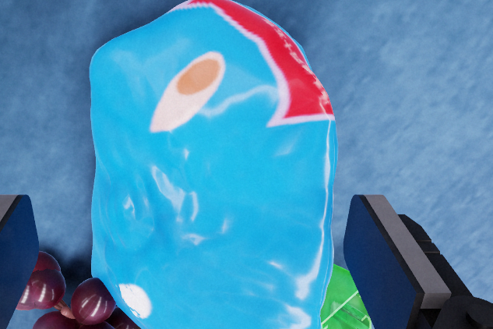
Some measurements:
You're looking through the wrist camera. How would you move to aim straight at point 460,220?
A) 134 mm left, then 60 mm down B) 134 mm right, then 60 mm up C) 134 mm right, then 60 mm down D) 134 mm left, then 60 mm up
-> C) 134 mm right, then 60 mm down
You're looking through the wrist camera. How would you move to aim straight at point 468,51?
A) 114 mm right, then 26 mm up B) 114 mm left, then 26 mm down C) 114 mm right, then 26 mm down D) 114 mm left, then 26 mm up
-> A) 114 mm right, then 26 mm up
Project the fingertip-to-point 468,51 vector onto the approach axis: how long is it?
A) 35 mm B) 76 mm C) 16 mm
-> B) 76 mm
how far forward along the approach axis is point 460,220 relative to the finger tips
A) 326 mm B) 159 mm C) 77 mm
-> C) 77 mm
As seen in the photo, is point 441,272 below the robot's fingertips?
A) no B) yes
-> B) yes
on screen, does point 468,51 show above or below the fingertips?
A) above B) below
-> A) above
